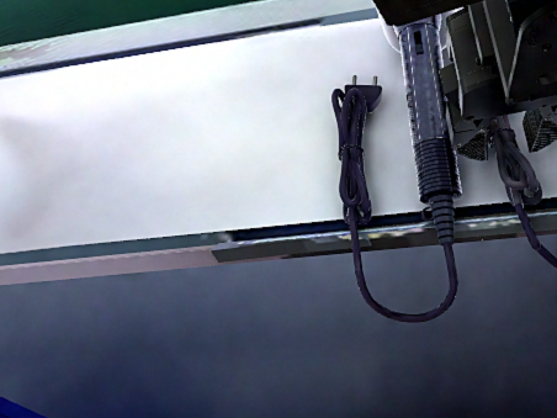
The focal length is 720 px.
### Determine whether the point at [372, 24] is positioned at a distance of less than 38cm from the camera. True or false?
False.

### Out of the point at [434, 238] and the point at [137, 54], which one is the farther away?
The point at [137, 54].

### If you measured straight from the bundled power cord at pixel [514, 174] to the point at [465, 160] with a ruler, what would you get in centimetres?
5.4cm.

